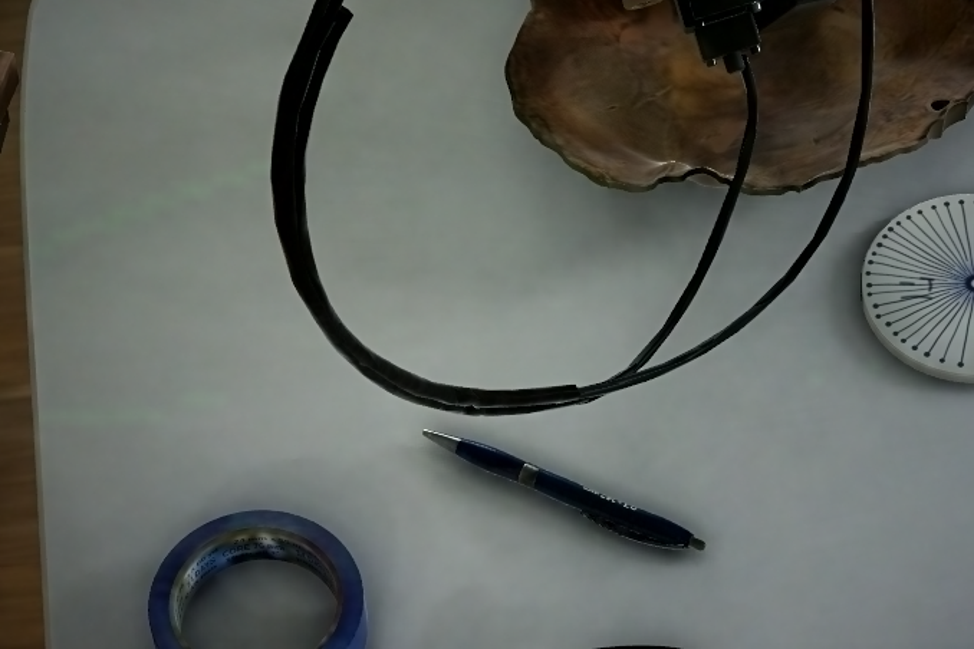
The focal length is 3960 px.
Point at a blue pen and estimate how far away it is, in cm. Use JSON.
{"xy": [506, 461], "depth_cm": 180.1}
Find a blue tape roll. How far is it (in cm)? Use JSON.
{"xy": [290, 546], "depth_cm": 177.4}
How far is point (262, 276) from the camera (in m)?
1.881
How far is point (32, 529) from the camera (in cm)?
266.7
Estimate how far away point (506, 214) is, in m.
1.895
